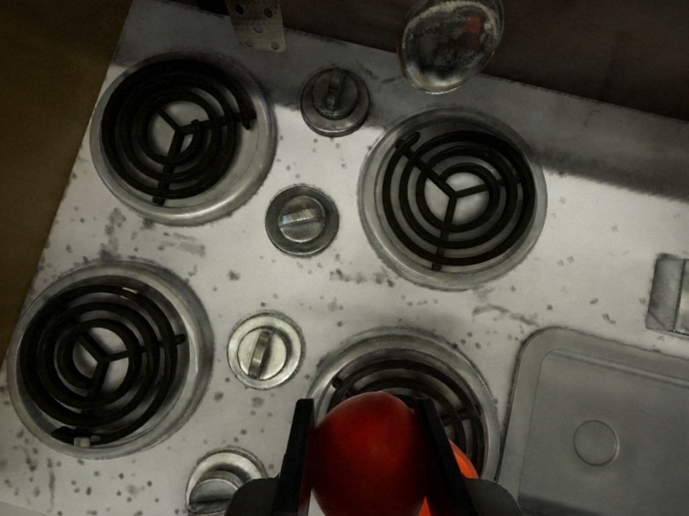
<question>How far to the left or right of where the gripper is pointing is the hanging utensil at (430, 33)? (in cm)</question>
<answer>From here, 3.3 centimeters right.</answer>
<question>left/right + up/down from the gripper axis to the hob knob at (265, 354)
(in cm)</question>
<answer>You'd move 5.9 centimeters left and 1.9 centimeters down.</answer>
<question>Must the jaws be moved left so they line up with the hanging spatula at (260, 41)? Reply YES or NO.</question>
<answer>YES</answer>
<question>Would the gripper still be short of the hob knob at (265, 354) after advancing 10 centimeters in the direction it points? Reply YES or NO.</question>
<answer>NO</answer>
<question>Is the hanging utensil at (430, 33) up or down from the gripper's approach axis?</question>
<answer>Go up.</answer>
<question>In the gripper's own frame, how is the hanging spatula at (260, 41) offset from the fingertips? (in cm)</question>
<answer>The gripper should go 5.4 centimeters left, 16.1 centimeters up and 9.2 centimeters forward.</answer>
